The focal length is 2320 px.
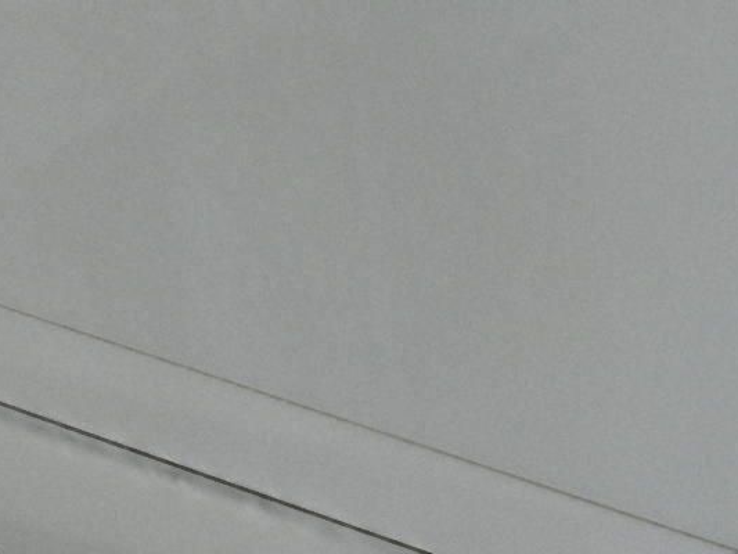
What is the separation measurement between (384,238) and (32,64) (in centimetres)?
5.3

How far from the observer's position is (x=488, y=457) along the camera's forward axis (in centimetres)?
30.7

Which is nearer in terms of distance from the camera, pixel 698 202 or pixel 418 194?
pixel 698 202

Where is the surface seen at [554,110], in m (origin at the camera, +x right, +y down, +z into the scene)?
(0.021, -0.019, 0.266)

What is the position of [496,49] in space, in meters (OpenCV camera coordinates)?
(0.015, -0.026, 0.265)

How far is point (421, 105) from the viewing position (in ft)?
0.91

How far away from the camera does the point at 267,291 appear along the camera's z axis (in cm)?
30.9

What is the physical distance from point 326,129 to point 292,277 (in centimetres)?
2.7

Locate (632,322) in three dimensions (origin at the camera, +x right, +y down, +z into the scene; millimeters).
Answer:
(32, 5, 280)

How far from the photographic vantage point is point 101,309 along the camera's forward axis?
12.97 inches

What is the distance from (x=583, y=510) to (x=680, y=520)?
1.4 centimetres

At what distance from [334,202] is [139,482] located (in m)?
0.07

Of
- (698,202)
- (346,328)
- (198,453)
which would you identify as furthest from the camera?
(198,453)

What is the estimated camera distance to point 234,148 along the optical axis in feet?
0.97

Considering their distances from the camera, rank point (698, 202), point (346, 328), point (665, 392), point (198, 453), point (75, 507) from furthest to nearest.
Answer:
point (75, 507) > point (198, 453) > point (346, 328) > point (665, 392) > point (698, 202)

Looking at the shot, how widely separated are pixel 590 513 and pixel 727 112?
0.07 metres

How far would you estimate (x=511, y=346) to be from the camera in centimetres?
29.3

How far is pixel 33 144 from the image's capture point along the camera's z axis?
0.32 m

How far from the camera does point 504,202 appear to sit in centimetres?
27.9

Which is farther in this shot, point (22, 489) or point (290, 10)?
point (22, 489)

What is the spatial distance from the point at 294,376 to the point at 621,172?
2.70 inches

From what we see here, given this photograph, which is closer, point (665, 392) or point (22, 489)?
point (665, 392)

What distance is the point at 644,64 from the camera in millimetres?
256
